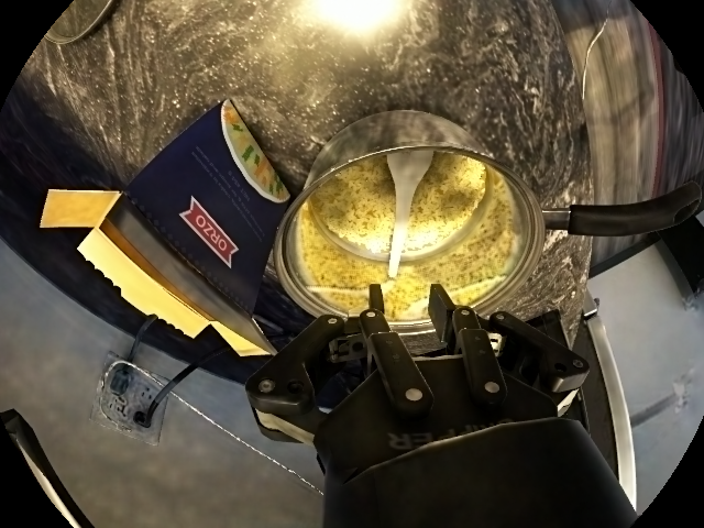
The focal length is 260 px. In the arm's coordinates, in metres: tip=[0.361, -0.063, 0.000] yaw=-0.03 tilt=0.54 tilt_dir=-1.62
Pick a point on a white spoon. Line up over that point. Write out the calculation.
White spoon: pixel (399, 163)
Spot straight below the gripper: (396, 225)
Error right in the picture: about 0.000 m
Error up in the picture: about 0.050 m
Picture right, in the arm's axes = (cos(yaw), sin(yaw)) = (cos(-0.03), sin(-0.03)) = (1.000, -0.030)
Picture up, in the arm's axes = (-sin(yaw), cos(yaw)) = (0.030, 1.000)
Move = error right * picture right + error up * picture up = 0.000 * (1.000, -0.030) + 0.050 * (0.030, 1.000) = (0.002, 0.050) m
Goal = tip + move = (0.361, -0.063) + (0.002, 0.050) = (0.363, -0.013) m
Length of the move = sqrt(0.002^2 + 0.050^2) = 0.050 m
Lined up before moving (within 0.02 m)? 0.050 >= 0.02, so no
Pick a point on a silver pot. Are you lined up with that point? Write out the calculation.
Silver pot: pixel (322, 282)
Spot straight below the gripper: (396, 225)
Error right in the picture: about -0.060 m
Error up in the picture: about -0.033 m
Picture right, in the arm's axes = (cos(yaw), sin(yaw)) = (cos(-0.03), sin(-0.03)) = (1.000, -0.030)
Picture up, in the arm's axes = (-sin(yaw), cos(yaw)) = (0.030, 1.000)
Move = error right * picture right + error up * picture up = -0.060 * (1.000, -0.030) + (-0.033) * (0.030, 1.000) = (-0.061, -0.031) m
Goal = tip + move = (0.361, -0.063) + (-0.061, -0.031) = (0.300, -0.094) m
Length of the move = sqrt((-0.061)^2 + (-0.031)^2) = 0.068 m
Lined up (within 0.02 m)? 0.068 >= 0.02, so no
